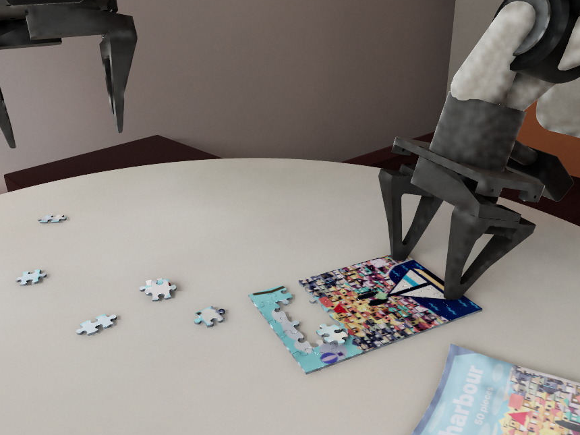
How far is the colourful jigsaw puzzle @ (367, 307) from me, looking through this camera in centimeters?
40.4
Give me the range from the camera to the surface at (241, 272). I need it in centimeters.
45.8
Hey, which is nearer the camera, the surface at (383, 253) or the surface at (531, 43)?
surface at (531, 43)
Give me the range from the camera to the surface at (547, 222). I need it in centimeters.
52.9
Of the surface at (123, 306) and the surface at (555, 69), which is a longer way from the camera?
surface at (123, 306)
